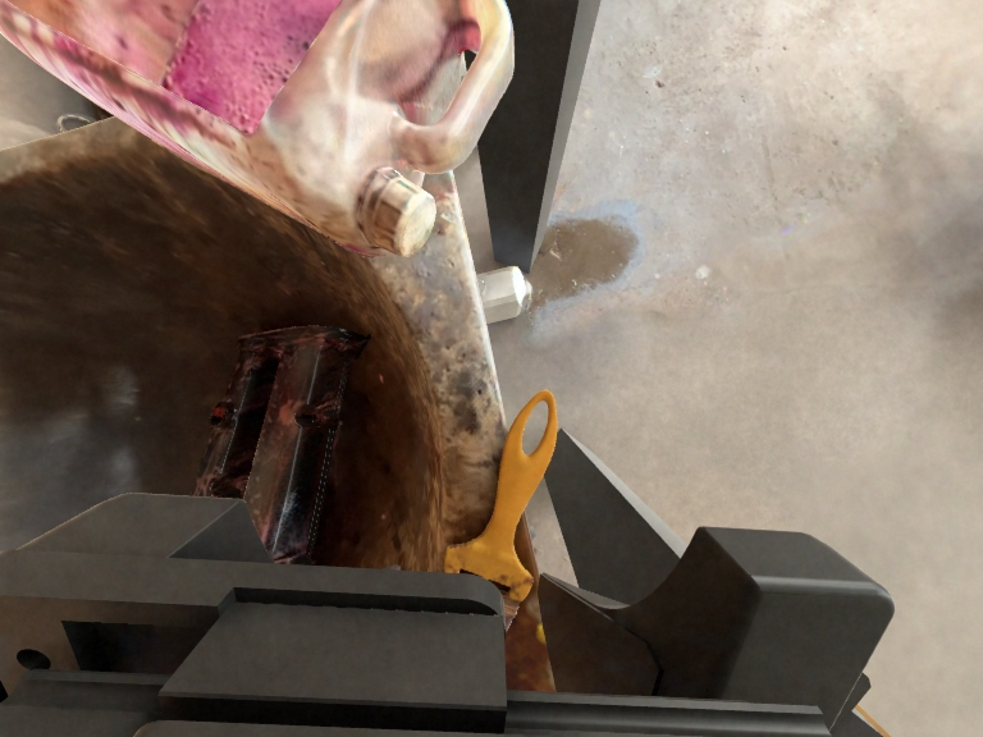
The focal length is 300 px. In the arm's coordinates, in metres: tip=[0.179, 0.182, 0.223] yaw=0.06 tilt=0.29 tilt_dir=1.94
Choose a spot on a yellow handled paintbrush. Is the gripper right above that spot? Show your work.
Yellow handled paintbrush: at (489, 558)
Going straight down, the gripper lands at: (489, 480)
Gap right in the picture ≈ 0.005 m
Gap up in the picture ≈ -0.060 m
Picture right, in the arm's axes = (cos(yaw), sin(yaw)) = (cos(0.06), sin(0.06)) = (0.998, 0.060)
Picture up, in the arm's axes = (-sin(yaw), cos(yaw)) = (-0.060, 0.998)
Move = gap right × picture right + gap up × picture up = 0.005 × (0.998, 0.060) + (-0.060) × (-0.060, 0.998) = (0.009, -0.060) m
Goal = tip + move = (0.179, 0.182) + (0.009, -0.060) = (0.188, 0.122) m
Distance to move = √(0.009² + (-0.060)²) = 0.061 m
Lined up (within 0.02 m)? 0.061 ≥ 0.02, so no
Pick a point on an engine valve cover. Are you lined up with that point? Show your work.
Engine valve cover: at (300, 410)
Going straight down, the gripper lands at: (489, 480)
Gap right in the picture ≈ -0.253 m
Gap up in the picture ≈ 0.027 m
Picture right, in the arm's axes = (cos(yaw), sin(yaw)) = (cos(0.06), sin(0.06)) = (0.998, 0.060)
Picture up, in the arm's axes = (-sin(yaw), cos(yaw)) = (-0.060, 0.998)
Move = gap right × picture right + gap up × picture up = -0.253 × (0.998, 0.060) + 0.027 × (-0.060, 0.998) = (-0.254, 0.012) m
Goal = tip + move = (0.179, 0.182) + (-0.254, 0.012) = (-0.075, 0.194) m
Distance to move = √((-0.254)² + 0.012²) = 0.254 m
Lined up (within 0.02 m)? 0.254 ≥ 0.02, so no
